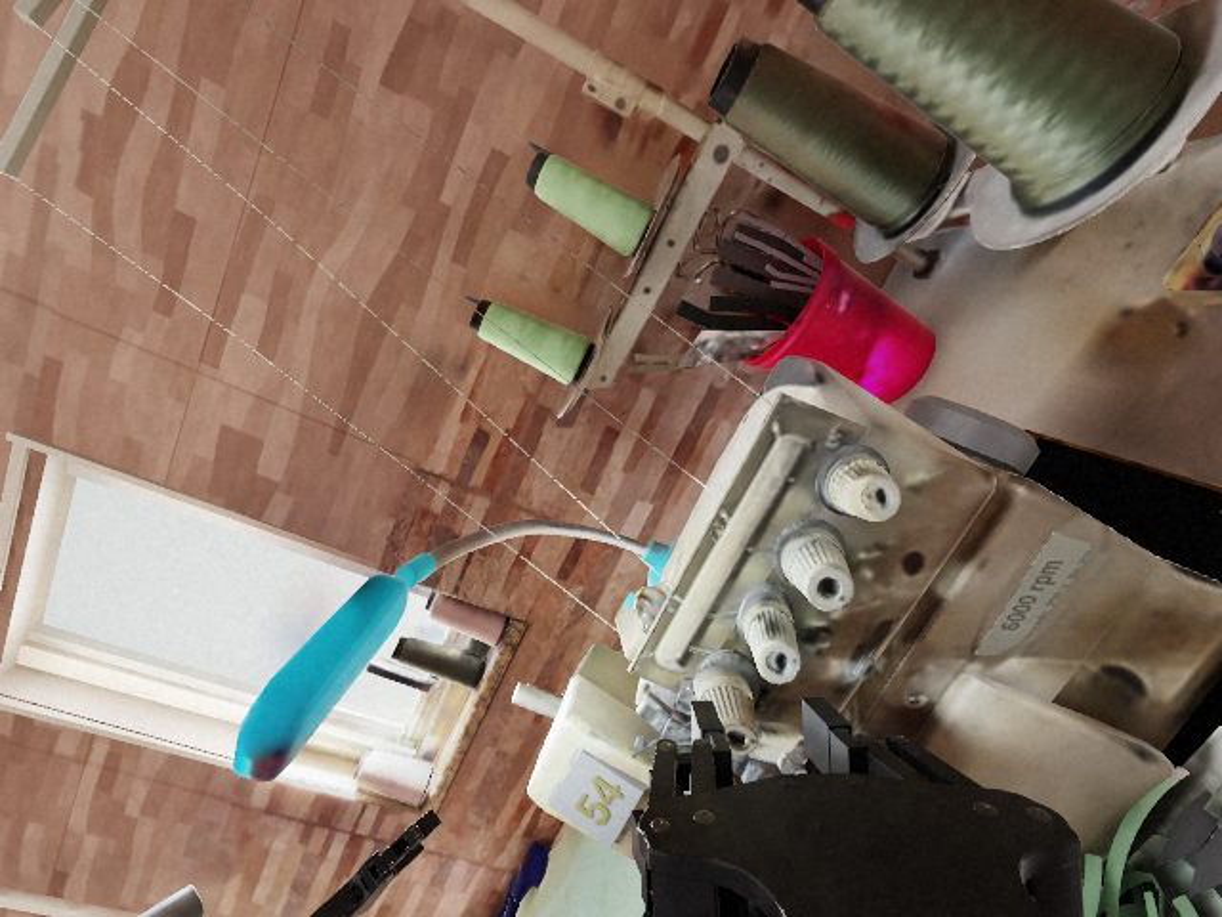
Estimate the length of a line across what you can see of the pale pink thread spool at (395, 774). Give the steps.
Actual size: about 10.3 cm
Endpoints: (359, 762), (427, 785)
Apparent size = sqrt((427 - 359)^2 + (785 - 762)^2) = 72 px
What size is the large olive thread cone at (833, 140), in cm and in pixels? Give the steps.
Actual size: about 17.3 cm
Endpoints: (716, 78), (931, 192)
Apparent size = sqrt((931 - 716)^2 + (192 - 78)^2) = 243 px
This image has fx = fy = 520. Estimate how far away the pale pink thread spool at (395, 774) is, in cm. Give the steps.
Depth = focal length * actual size / apparent size = 520 * 10.3 / 72 = 74.4 cm
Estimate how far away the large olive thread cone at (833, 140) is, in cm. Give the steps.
Depth = focal length * actual size / apparent size = 520 * 17.3 / 243 = 37.0 cm
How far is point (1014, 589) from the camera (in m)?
0.216
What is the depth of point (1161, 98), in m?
0.240
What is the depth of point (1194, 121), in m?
0.218
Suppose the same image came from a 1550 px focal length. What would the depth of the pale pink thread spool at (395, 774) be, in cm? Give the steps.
Depth = focal length * actual size / apparent size = 1550 * 10.3 / 72 = 221.7 cm
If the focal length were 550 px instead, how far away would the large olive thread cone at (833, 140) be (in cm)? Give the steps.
Depth = focal length * actual size / apparent size = 550 * 17.3 / 243 = 39.2 cm
